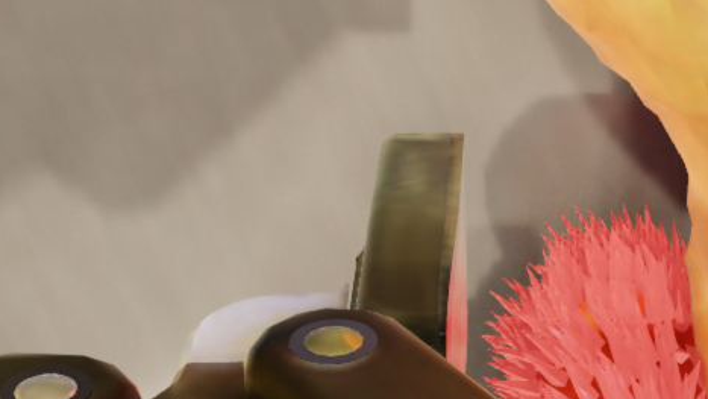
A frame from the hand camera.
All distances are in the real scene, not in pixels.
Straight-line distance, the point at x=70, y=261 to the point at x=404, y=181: 7.9 cm.
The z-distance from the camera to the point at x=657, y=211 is 20.6 cm.
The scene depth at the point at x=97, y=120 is 21.0 cm.
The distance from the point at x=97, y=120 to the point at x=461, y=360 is 7.3 cm.
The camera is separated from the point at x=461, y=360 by 15.2 cm.
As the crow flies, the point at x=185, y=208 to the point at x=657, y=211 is 5.5 cm.
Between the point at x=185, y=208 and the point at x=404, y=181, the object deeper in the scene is the point at x=185, y=208.
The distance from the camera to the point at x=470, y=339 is 21.3 cm.
